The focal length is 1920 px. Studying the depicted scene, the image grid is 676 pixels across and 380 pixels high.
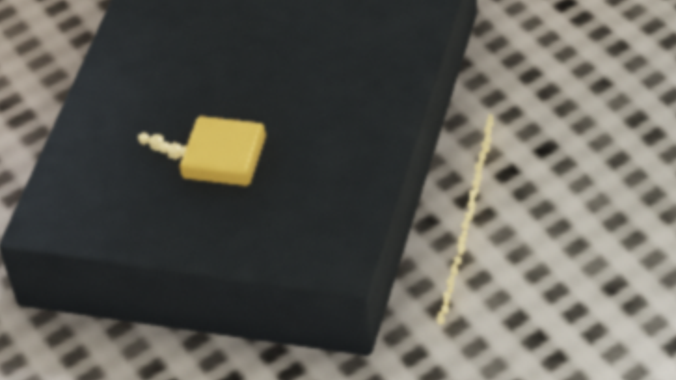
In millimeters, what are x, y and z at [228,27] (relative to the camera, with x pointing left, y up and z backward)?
(15, 22, -257)

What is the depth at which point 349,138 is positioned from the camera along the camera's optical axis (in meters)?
0.24

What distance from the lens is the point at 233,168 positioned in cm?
23.7

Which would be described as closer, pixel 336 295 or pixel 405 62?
pixel 336 295

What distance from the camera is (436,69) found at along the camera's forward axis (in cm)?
25.0

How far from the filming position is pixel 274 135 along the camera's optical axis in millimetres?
244

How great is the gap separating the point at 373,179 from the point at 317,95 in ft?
0.05

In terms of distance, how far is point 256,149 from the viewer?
0.786 ft

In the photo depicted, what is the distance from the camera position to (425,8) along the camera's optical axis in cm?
25.7

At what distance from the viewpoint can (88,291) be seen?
0.24 metres

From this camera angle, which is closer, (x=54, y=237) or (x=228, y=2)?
(x=54, y=237)

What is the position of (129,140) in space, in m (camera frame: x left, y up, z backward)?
(0.026, 0.006, -0.245)

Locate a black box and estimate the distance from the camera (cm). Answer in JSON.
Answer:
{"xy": [257, 213], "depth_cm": 23.6}

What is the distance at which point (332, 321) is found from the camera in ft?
0.76

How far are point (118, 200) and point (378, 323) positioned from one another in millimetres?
35

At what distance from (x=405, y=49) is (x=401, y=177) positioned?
0.02 m

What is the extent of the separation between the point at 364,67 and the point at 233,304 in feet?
0.12
